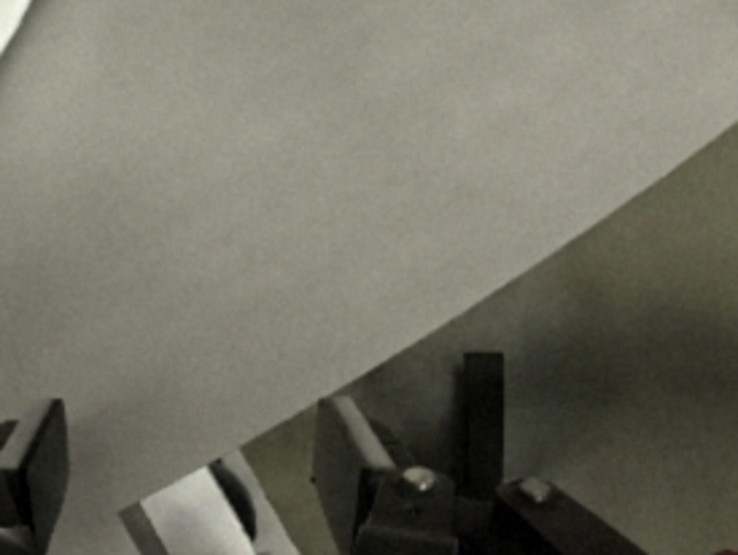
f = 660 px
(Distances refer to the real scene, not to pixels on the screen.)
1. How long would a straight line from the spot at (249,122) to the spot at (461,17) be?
11.5 centimeters
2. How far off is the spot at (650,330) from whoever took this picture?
127.9 centimeters
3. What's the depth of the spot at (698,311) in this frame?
130.4 centimeters
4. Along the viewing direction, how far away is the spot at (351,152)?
27.6 centimeters
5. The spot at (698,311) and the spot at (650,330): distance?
13.8 centimeters
